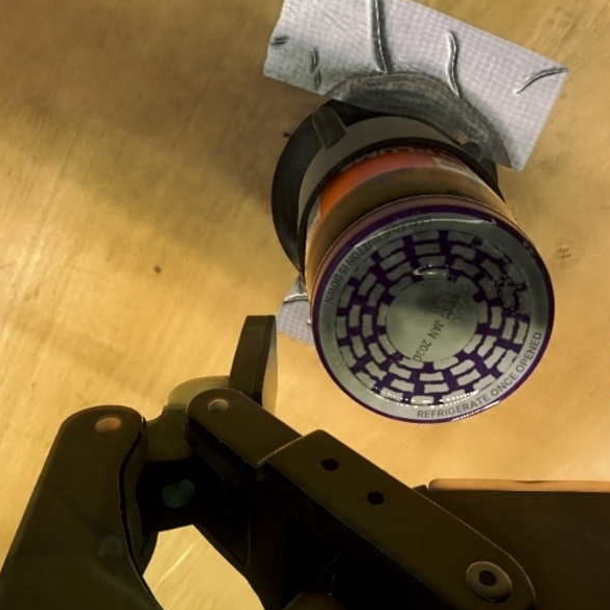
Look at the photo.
### How far left/right must the TCP travel to sit in line with the black holder at column 468, row 101?
right by 36 mm

### For the black holder at column 468, row 101, give the up-or-down offset from the gripper's boresight in the wrist image.
up by 45 mm

### Does the spot at column 31, row 306 lie on the left-hand or right-hand side of the gripper?
left

### Compute the distance between the fingertips and the spot at column 311, row 344.
approx. 162 mm

### Could you work out how far sideways the hand must move to line up with the spot at column 300, row 96?
left by 39 mm

### As the gripper's camera sees it, which way, up or down, to aim at the spot at column 300, row 96?
up

### gripper pushed 280 mm where it points... still short of the black holder at column 468, row 101?
no

